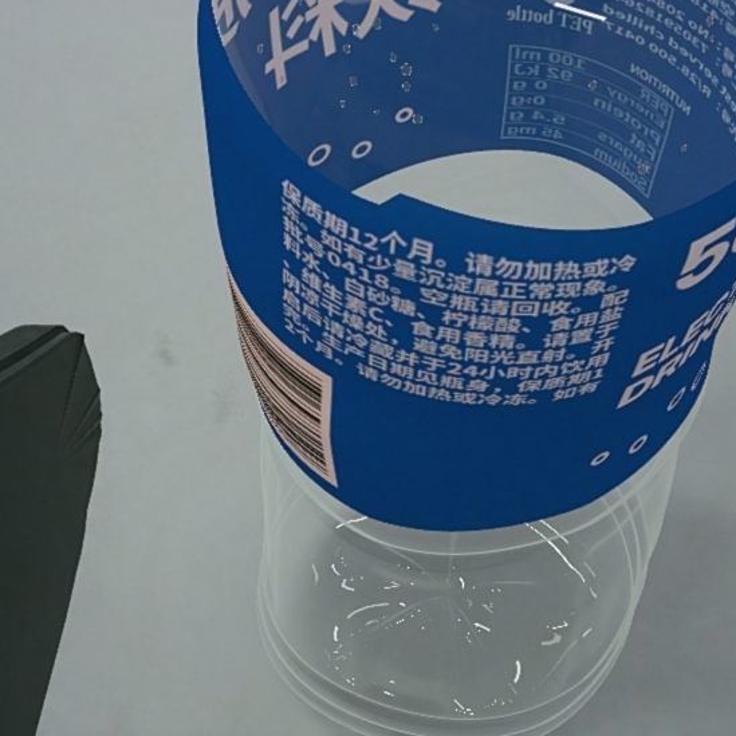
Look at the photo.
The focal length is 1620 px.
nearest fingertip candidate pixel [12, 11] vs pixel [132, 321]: pixel [132, 321]
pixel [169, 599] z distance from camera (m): 0.298
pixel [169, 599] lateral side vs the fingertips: left
